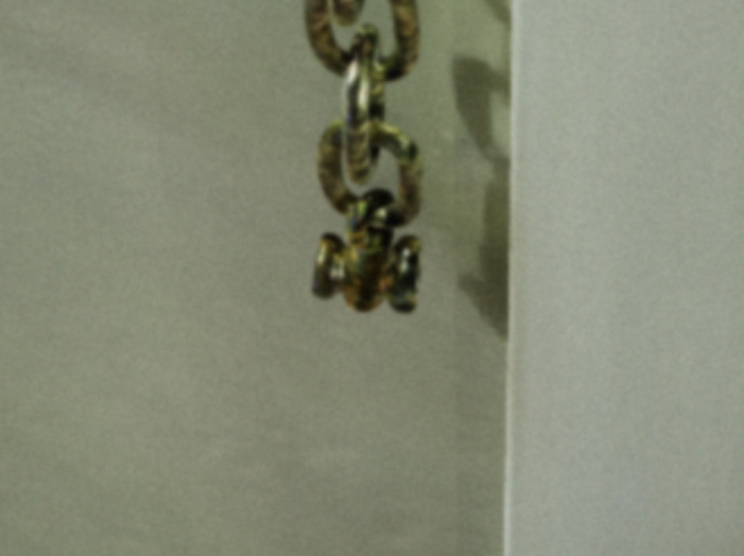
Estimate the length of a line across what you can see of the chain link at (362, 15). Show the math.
True size: about 1.4 cm
Endpoints: (303, 18), (420, 14)
Size in pixels = sqrt((420 - 303)^2 + (18 - 14)^2) = 117 px
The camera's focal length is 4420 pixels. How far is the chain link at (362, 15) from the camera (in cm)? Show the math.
Distance = focal length * true size / size in pixels = 4420 * 1.4 / 117 = 52.9 cm
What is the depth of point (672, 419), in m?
0.569
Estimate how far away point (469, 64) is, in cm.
54.7
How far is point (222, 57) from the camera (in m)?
0.575
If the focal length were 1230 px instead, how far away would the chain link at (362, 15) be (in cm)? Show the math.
Distance = focal length * true size / size in pixels = 1230 * 1.4 / 117 = 14.7 cm
